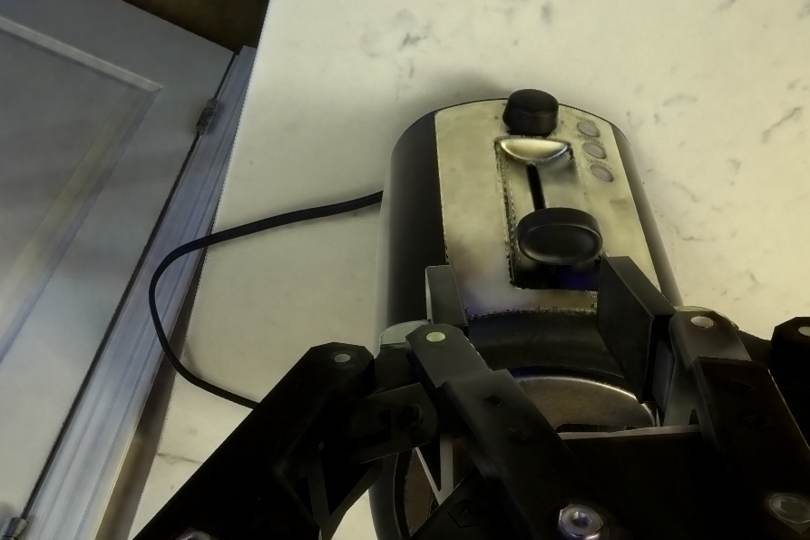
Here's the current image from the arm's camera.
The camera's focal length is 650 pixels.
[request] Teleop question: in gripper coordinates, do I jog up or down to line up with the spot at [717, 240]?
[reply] Down.
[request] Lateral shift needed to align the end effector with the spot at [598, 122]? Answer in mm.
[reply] Right 80 mm.
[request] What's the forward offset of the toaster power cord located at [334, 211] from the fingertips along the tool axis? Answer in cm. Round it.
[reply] 25 cm.
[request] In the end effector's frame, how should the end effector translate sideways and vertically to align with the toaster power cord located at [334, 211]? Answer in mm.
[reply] Left 75 mm, down 55 mm.
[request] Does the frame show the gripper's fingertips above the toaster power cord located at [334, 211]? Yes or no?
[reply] No.
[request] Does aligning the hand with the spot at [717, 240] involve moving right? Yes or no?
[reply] Yes.
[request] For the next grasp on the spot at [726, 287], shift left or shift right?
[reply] Right.
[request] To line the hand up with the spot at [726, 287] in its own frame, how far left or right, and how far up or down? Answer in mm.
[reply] Right 214 mm, down 126 mm.
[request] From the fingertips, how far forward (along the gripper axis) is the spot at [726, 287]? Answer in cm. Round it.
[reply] 28 cm.
